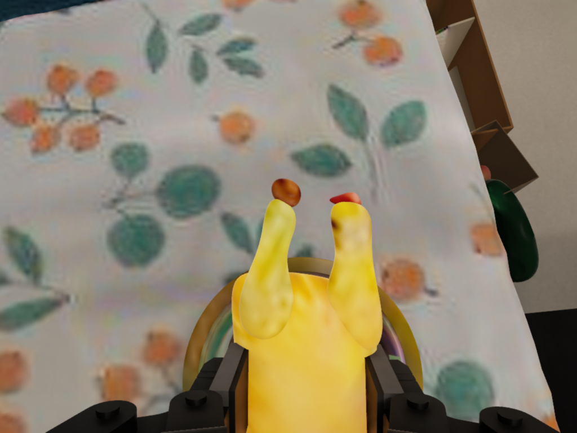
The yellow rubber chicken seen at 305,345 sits 13cm from the camera.
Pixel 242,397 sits 13cm from the camera.
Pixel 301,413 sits 13cm from the camera.
